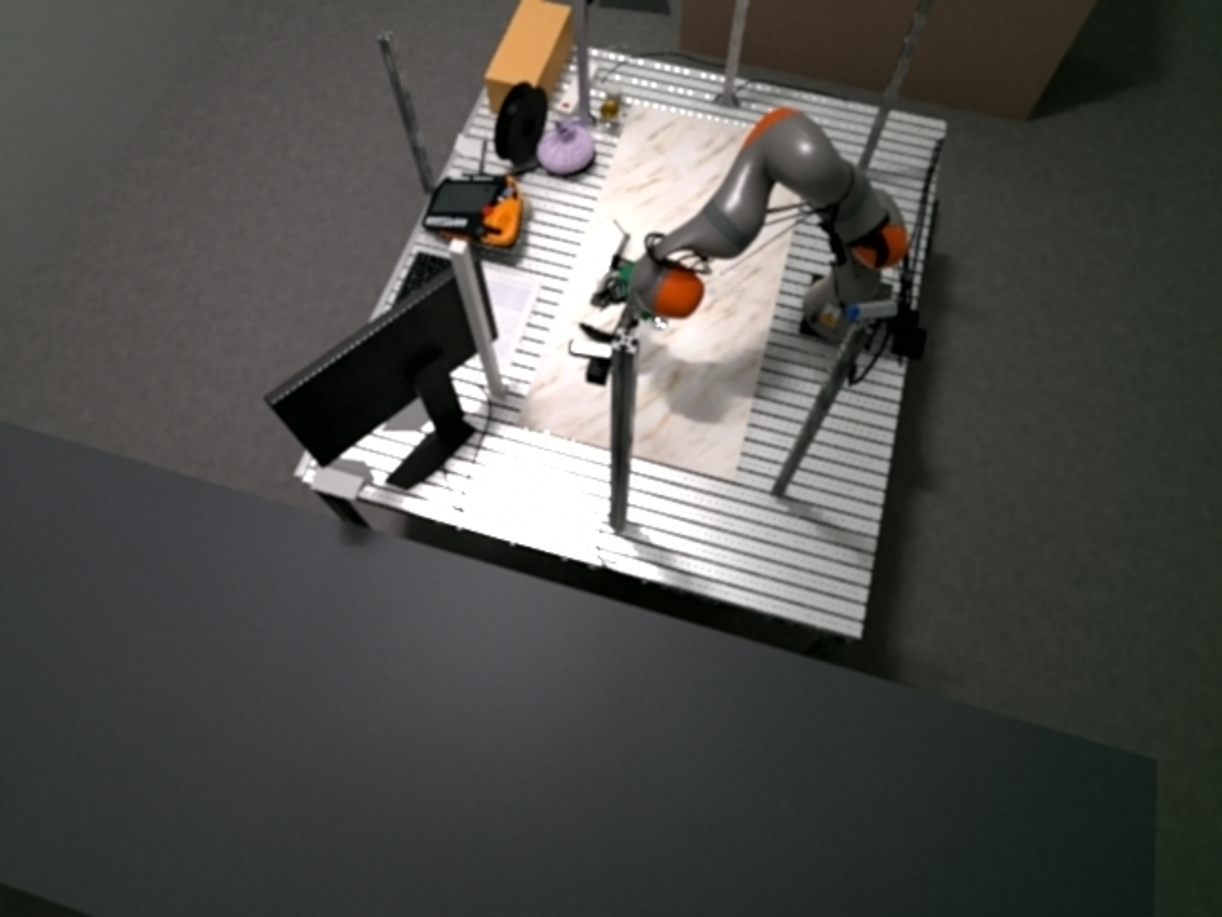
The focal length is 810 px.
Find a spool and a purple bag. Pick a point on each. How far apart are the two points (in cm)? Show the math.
Spool: pixel (514, 113), depth ≈ 234.1 cm
Purple bag: pixel (562, 144), depth ≈ 245.9 cm
Difference across the image ≈ 13.8 cm
Depth difference = 245.9 - 234.1 = 11.8 cm
Distance = √(difference across the image² + depth difference²) = √(13.8² + 11.8²) = 18.2 cm
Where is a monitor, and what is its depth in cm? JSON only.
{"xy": [333, 383], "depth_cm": 170.2}
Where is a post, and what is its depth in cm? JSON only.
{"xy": [464, 266], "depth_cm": 168.1}
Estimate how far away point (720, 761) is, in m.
1.843
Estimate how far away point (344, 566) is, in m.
2.026
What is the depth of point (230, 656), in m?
1.938
